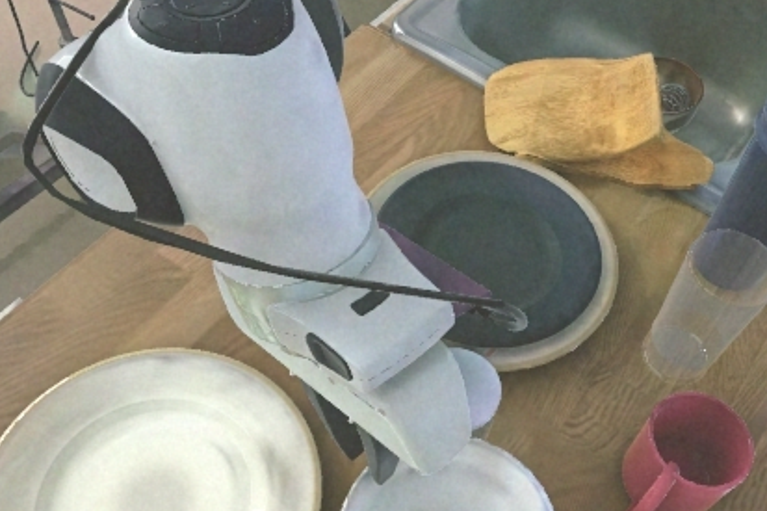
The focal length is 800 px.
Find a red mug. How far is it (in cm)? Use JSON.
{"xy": [712, 454], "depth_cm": 67.1}
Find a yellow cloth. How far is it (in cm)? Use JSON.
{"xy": [595, 112], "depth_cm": 84.0}
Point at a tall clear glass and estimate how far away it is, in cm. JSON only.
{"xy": [686, 333], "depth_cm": 66.2}
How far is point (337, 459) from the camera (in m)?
0.67
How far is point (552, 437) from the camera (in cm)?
69.3
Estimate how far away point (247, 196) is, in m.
0.35
